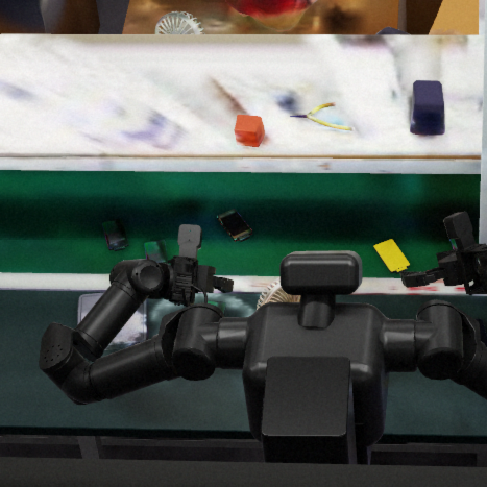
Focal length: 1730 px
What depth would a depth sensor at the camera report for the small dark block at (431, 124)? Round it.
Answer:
About 12 feet
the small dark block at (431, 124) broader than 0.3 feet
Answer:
Nope
